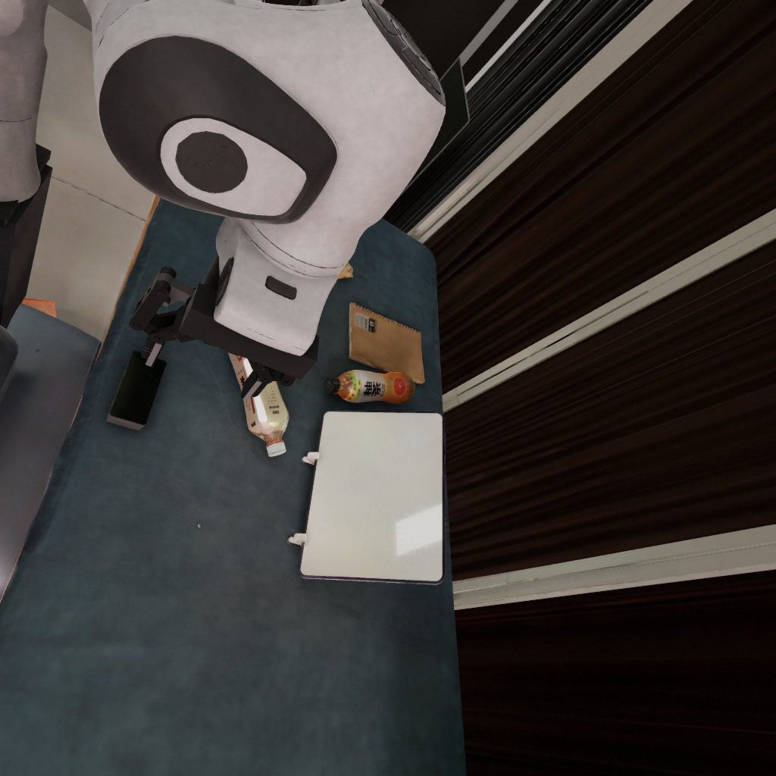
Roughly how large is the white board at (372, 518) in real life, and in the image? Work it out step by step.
Physical span ~ 29.6 cm
Opposite edges: (371, 581), (375, 410)
Apparent span = sqrt((375 - 371)**2 + (581 - 410)**2) = 171 px
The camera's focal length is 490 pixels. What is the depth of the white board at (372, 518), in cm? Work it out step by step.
Depth = focal length * physical span / apparent span = 490 * 29.6 / 171 = 84.8 cm
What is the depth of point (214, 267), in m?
0.364
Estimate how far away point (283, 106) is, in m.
0.231
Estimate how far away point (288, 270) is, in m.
0.326
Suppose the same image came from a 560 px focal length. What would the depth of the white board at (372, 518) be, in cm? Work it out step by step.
Depth = focal length * physical span / apparent span = 560 * 29.6 / 171 = 96.9 cm
